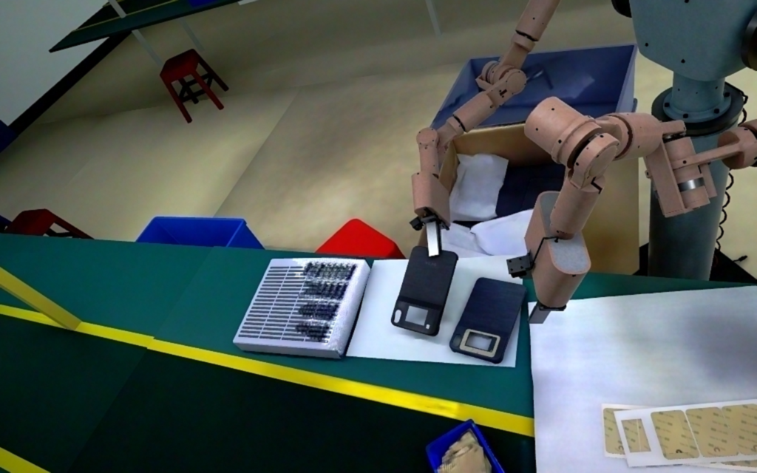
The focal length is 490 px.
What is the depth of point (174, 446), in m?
1.22
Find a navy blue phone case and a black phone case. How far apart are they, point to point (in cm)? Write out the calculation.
Navy blue phone case: pixel (491, 301), depth: about 113.1 cm
Black phone case: pixel (435, 276), depth: about 114.4 cm
Offset in the image plane: about 13.9 cm
Depth offset = 114.4 - 113.1 = 1.3 cm
Distance = sqrt(offset in the image plane^2 + depth offset^2) = sqrt(13.9^2 + 1.3^2) = 14.0 cm
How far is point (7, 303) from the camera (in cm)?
196.3
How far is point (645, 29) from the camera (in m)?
1.05
